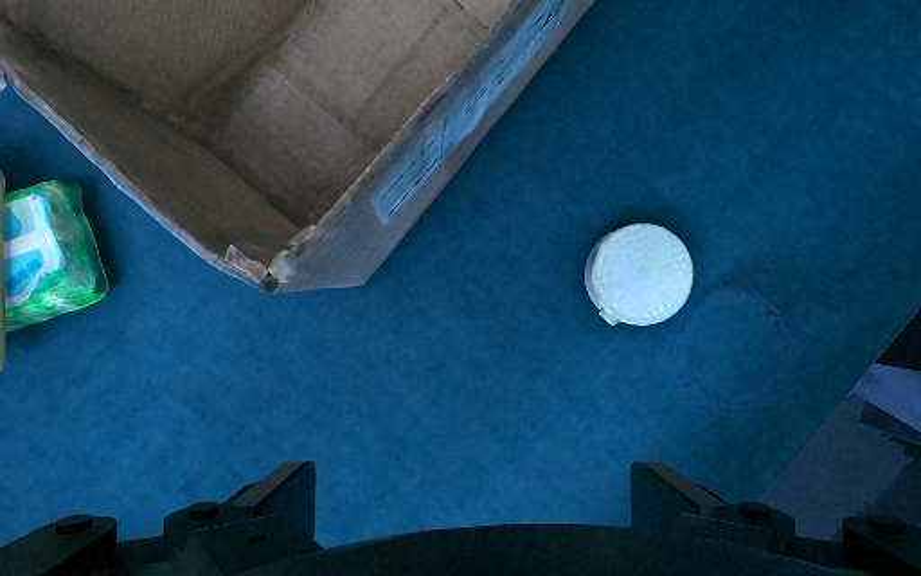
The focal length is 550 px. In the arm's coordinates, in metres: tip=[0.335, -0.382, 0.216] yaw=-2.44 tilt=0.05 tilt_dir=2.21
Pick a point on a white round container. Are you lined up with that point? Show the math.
White round container: at (634, 287)
Spot straight below the gripper: (466, 382)
Error right in the image ≈ 0.092 m
Error up in the image ≈ 0.056 m
Image right, in the arm's axes = (cos(yaw), sin(yaw)) = (cos(-2.44), sin(-2.44)) = (-0.764, -0.645)
Image up, in the arm's axes = (-sin(yaw), cos(yaw)) = (0.645, -0.764)
Move = error right × image right + error up × image up = 0.092 × (-0.764, -0.645) + 0.056 × (0.645, -0.764) = (-0.034, -0.102) m
Goal = tip + move = (0.335, -0.382) + (-0.034, -0.102) = (0.301, -0.484) m
Length of the move = √((-0.034)² + (-0.102)²) = 0.108 m
Lined up (within 0.02 m)? 0.108 ≥ 0.02, so no
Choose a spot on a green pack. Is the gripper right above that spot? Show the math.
Green pack: at (53, 265)
Spot straight below the gripper: (466, 382)
Error right in the image ≈ -0.222 m
Error up in the image ≈ 0.067 m
Image right, in the arm's axes = (cos(yaw), sin(yaw)) = (cos(-2.44), sin(-2.44)) = (-0.764, -0.645)
Image up, in the arm's axes = (-sin(yaw), cos(yaw)) = (0.645, -0.764)
Move = error right × image right + error up × image up = -0.222 × (-0.764, -0.645) + 0.067 × (0.645, -0.764) = (0.213, 0.092) m
Goal = tip + move = (0.335, -0.382) + (0.213, 0.092) = (0.548, -0.290) m
Length of the move = √(0.213² + 0.092²) = 0.232 m
Lined up (within 0.02 m)? 0.232 ≥ 0.02, so no
